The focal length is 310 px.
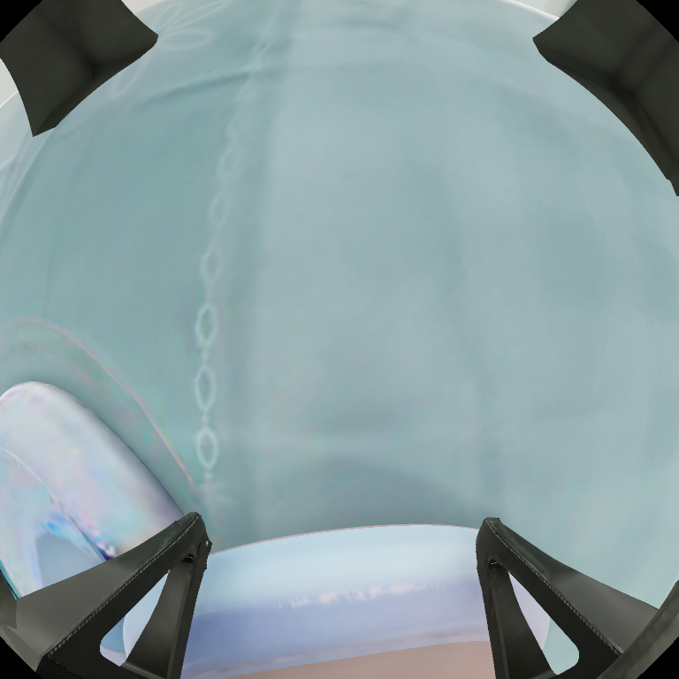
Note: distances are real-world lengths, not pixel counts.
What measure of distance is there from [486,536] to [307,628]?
0.06m

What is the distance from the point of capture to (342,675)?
0.209 feet

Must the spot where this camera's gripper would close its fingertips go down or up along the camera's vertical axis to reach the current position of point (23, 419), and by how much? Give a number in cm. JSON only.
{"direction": "up", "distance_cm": 2.1}

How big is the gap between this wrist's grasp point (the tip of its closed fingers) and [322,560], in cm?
1.2

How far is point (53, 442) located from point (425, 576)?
0.17m

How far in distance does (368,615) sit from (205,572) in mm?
58

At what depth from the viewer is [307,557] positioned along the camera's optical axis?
0.281 feet

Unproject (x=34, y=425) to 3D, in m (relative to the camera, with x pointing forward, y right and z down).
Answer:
(0.100, -0.157, 0.044)

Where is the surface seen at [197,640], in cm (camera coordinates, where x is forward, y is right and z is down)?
(6.2, -4.9, 10.3)

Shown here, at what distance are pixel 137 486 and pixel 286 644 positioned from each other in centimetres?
9.5

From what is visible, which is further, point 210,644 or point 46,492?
point 46,492

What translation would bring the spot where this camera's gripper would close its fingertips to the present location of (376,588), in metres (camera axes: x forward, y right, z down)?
(-0.008, 0.011, 0.016)

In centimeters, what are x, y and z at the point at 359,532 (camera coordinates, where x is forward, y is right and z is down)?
(9.5, 0.7, 6.8)

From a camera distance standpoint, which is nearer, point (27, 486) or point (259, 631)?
point (259, 631)

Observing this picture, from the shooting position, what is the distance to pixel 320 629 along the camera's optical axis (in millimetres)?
66

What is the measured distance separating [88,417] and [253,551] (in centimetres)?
10.7

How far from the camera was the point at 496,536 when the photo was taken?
0.07m

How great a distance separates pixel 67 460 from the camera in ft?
0.32

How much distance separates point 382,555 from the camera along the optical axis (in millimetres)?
87

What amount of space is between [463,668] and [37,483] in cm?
21.2

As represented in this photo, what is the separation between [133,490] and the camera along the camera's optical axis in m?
0.11

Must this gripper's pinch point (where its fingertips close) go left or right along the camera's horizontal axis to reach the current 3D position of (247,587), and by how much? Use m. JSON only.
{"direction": "left", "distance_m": 0.031}

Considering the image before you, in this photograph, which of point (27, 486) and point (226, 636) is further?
point (27, 486)

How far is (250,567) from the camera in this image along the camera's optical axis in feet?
0.27

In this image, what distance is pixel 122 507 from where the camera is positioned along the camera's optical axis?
101 mm
